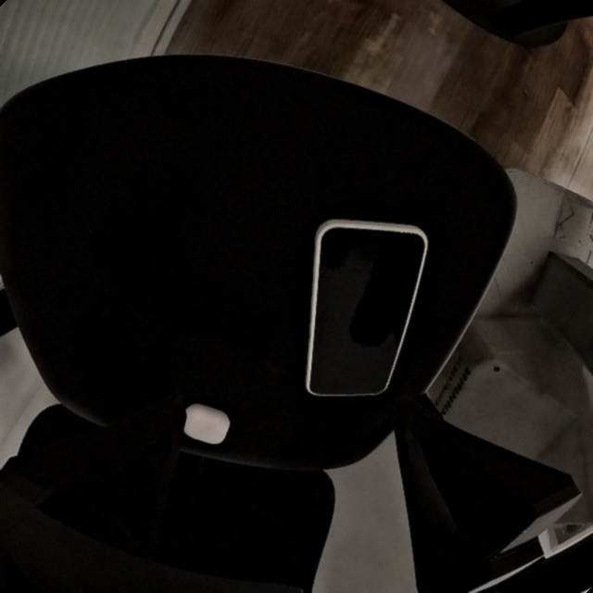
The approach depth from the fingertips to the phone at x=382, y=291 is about 4 in.
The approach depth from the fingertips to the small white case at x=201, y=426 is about 5 in.
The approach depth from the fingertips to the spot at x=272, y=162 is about 4 in.
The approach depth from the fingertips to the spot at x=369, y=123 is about 4 in.
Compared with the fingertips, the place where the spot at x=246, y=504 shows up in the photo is lower.
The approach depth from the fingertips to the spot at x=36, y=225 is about 4 in.
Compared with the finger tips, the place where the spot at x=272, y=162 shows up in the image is higher.
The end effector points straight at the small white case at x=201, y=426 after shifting 4 in to the left and 6 in down.
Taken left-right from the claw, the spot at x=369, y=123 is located 2 in to the right.
